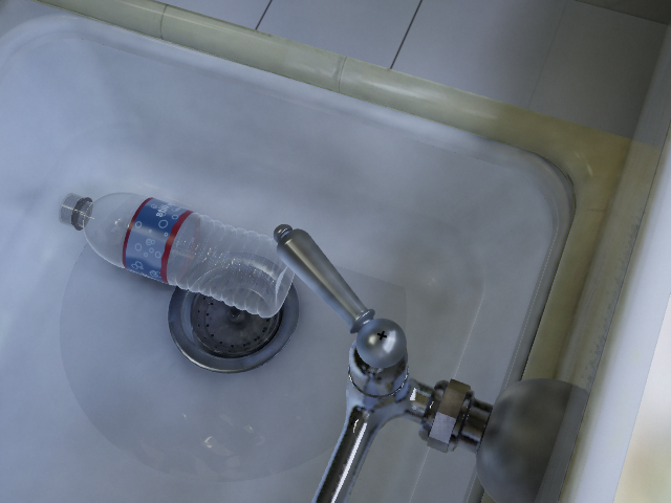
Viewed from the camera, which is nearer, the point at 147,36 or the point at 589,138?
the point at 589,138

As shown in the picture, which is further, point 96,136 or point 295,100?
point 96,136

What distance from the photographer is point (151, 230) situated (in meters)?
0.817

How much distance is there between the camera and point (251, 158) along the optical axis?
0.860 metres

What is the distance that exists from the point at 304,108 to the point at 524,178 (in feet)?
0.590

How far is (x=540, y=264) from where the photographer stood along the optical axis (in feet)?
2.329

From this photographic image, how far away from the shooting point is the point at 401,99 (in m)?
0.739

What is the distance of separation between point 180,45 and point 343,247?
0.223 metres

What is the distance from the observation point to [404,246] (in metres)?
0.856

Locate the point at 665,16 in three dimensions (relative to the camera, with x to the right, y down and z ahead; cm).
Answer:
(25.0, -17.8, 75.0)

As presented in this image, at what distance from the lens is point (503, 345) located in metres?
0.700

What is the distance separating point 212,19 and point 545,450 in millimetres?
457

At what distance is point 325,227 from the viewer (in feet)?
2.867

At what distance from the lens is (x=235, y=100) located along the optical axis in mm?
803

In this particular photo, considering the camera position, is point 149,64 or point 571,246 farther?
point 149,64

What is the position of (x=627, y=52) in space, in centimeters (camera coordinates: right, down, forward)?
(21.7, -14.8, 73.6)

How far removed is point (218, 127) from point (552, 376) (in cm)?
36.8
